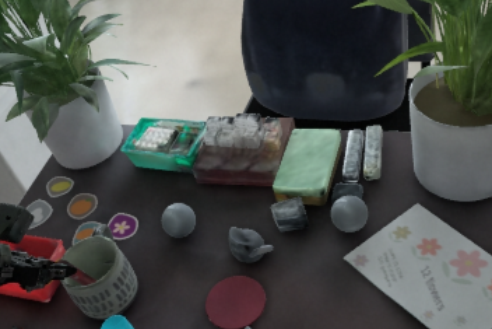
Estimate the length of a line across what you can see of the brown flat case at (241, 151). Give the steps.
Real size ≈ 15.9 cm
Opposite edges: (198, 151), (284, 151)
Size in pixels = 284 − 198 = 86 px
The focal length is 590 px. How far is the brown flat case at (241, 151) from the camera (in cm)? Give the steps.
Distance from the camera = focal length × real size ÷ size in pixels = 590 × 15.9 ÷ 86 = 109.1 cm
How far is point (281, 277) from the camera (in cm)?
87.5
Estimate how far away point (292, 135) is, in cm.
102.1
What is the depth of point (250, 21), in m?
1.368
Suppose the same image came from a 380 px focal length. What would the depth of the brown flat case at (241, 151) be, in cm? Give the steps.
Distance from the camera = focal length × real size ÷ size in pixels = 380 × 15.9 ÷ 86 = 70.3 cm
